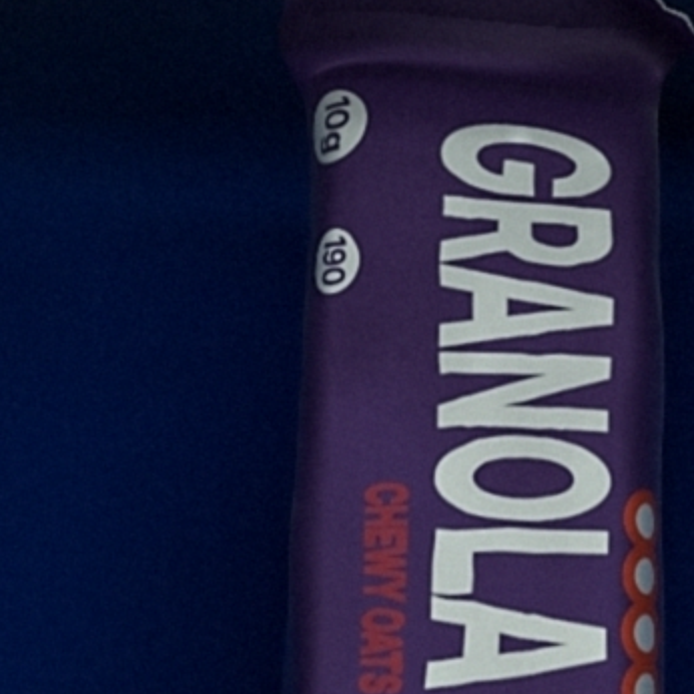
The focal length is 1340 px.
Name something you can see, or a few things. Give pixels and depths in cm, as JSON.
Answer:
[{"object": "purple snack bar", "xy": [492, 229], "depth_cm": 13.5}]

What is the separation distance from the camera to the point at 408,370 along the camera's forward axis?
13.2 centimetres

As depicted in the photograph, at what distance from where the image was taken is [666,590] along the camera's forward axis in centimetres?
19.1

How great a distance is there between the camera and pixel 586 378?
13.1cm

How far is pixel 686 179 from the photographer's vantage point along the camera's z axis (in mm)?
256

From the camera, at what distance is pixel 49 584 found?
0.20 meters

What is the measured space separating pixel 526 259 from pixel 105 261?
0.444ft

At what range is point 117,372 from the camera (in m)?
0.23

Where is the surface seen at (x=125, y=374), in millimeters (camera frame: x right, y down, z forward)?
(-37, 4, 233)

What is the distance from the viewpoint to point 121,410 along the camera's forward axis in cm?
22.7

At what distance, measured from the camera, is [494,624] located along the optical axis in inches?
4.98

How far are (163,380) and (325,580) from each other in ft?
0.35

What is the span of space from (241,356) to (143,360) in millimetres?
17

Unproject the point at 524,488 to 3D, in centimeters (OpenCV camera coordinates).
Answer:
(1.7, 1.4, 12.9)
